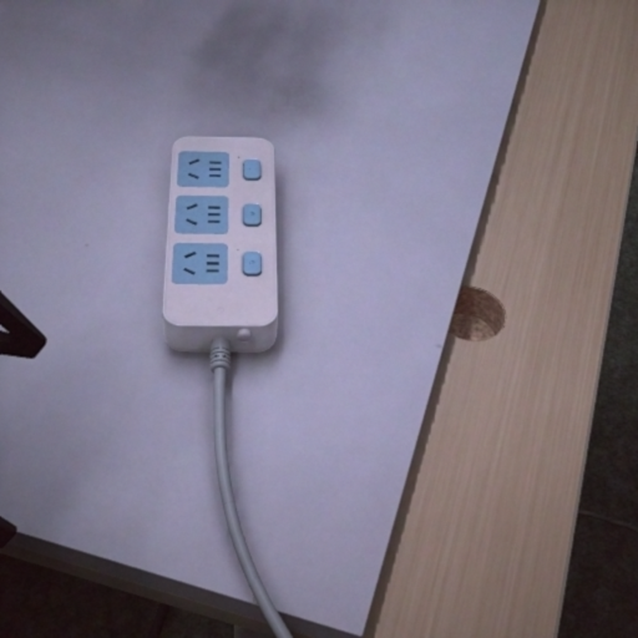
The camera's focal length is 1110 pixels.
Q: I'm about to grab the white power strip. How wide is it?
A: 69 mm
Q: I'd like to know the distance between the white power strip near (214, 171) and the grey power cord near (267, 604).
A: 300 mm
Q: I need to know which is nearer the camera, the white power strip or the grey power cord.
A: the grey power cord
